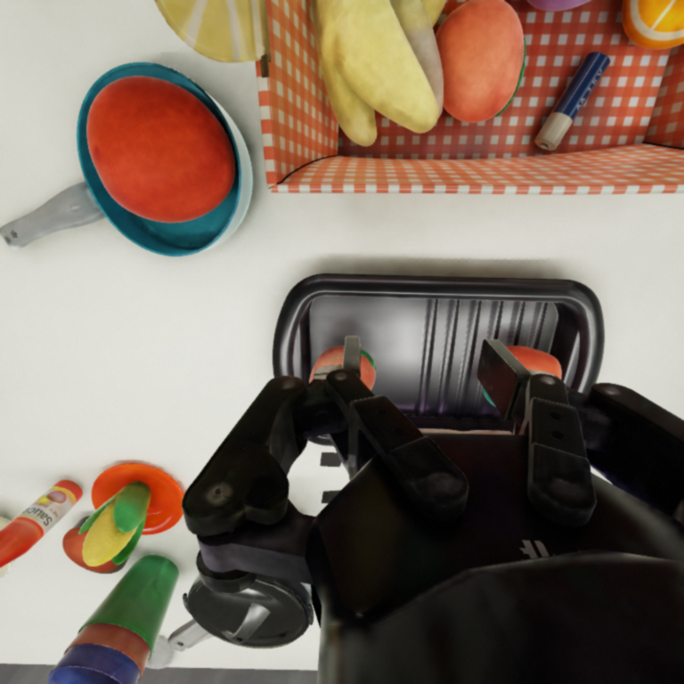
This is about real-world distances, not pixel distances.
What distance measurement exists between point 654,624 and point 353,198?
258 millimetres

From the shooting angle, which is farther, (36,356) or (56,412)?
(56,412)

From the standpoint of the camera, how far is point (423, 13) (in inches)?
6.44

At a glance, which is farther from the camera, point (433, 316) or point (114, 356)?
point (114, 356)

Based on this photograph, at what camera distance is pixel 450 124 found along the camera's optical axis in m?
0.221

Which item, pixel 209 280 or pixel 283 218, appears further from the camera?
pixel 209 280

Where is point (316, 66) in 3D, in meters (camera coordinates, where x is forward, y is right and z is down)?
(0.185, -0.014, -0.153)

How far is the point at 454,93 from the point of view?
182 millimetres

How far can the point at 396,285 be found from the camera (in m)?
0.241

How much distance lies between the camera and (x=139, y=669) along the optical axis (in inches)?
12.85

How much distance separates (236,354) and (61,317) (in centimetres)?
16.0

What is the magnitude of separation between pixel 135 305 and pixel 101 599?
439 millimetres

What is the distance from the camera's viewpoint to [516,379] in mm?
128

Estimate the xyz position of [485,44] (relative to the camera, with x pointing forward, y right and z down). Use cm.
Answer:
(16.2, 7.0, -14.5)

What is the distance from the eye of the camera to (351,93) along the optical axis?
176mm

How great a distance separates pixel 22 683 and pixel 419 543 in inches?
48.68

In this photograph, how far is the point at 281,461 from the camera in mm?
101
